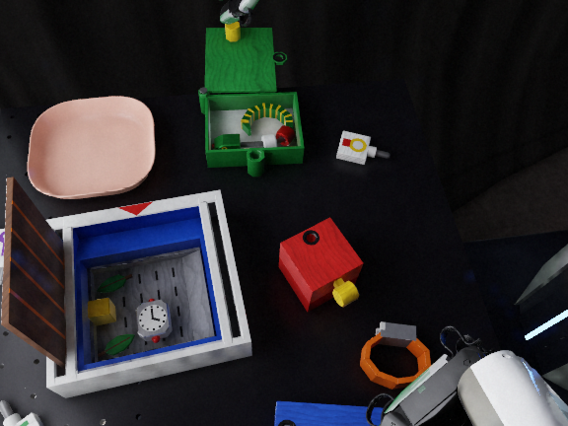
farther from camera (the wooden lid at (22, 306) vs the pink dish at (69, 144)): the pink dish
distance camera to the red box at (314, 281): 44.9 centimetres
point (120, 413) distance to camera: 43.9 centimetres
